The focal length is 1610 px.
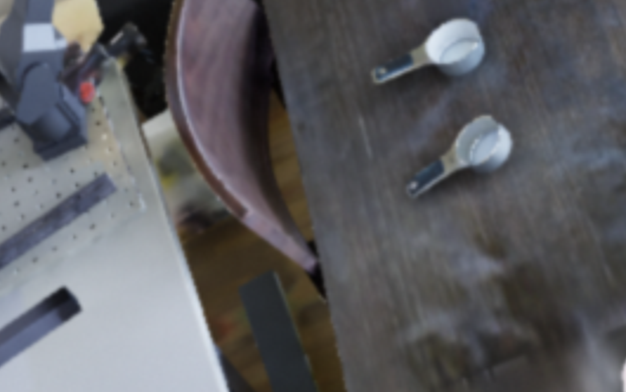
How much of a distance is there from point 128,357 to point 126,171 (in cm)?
25.4

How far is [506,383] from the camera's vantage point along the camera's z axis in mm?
1589

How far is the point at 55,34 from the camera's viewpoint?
6.126 feet

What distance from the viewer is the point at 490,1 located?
75.20 inches

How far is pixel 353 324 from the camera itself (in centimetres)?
170.9

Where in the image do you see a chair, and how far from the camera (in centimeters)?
(199,62), 194.6 centimeters

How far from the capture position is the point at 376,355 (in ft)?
5.488

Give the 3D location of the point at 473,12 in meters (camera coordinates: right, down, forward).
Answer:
(0.189, -0.216, 1.910)

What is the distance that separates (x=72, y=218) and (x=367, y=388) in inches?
17.31

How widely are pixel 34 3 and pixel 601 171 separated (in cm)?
66.0

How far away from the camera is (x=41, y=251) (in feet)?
6.132

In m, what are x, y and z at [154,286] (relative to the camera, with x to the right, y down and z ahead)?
(-0.176, 0.101, 1.787)

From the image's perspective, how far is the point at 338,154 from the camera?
1863 millimetres

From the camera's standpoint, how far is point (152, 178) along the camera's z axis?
6.205ft
